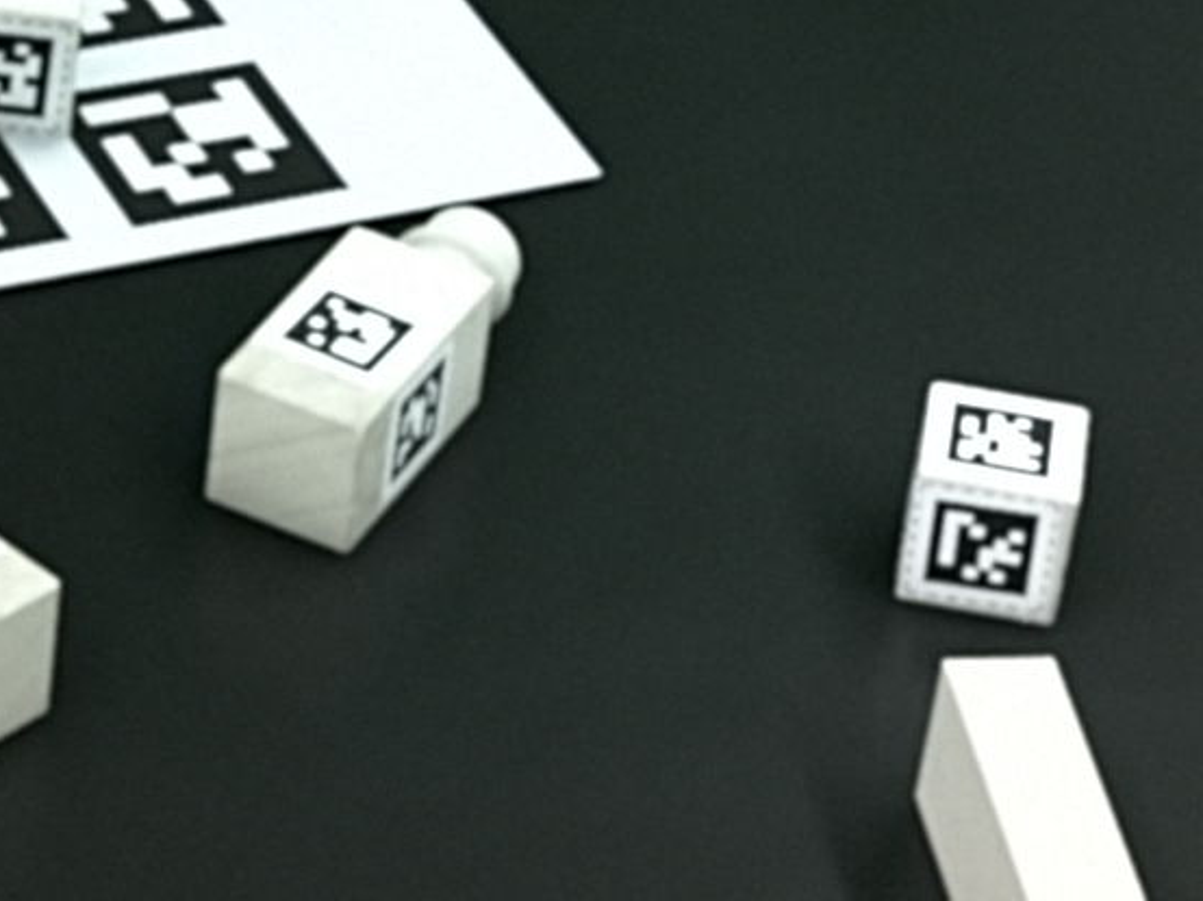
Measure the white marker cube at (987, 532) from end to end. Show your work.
Real size: about 4.1 cm
Endpoints: (974, 609), (1012, 397)
Apparent size = sqrt((1012 - 974)^2 + (609 - 397)^2) = 215 px
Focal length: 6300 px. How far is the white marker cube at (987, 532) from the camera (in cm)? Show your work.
Distance = focal length * real size / apparent size = 6300 * 4.1 / 215 = 120.1 cm
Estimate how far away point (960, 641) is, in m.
1.167
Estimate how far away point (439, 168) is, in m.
1.269
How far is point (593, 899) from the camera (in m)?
1.098
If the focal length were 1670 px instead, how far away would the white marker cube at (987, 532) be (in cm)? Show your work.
Distance = focal length * real size / apparent size = 1670 * 4.1 / 215 = 31.8 cm
